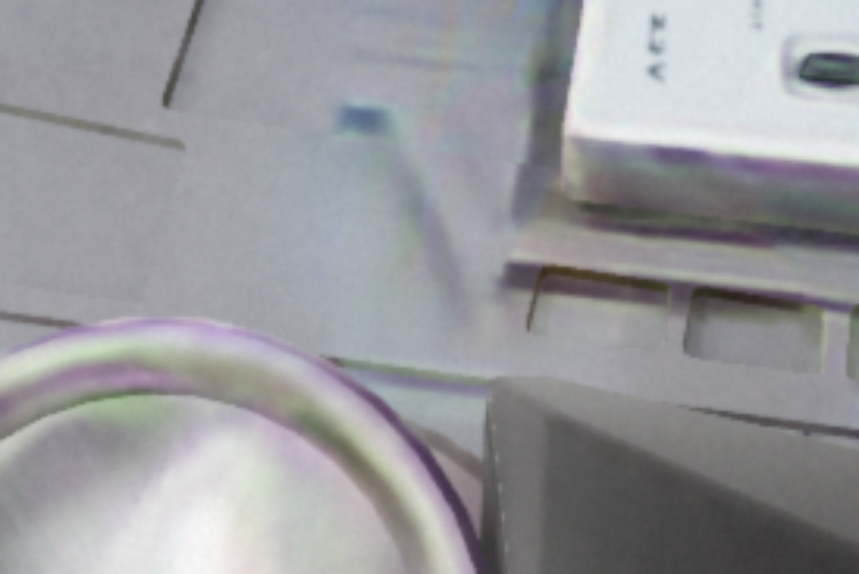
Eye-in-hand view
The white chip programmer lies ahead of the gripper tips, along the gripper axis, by 14.0 centimeters.
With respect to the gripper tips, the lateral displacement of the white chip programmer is 6.5 centimeters right.
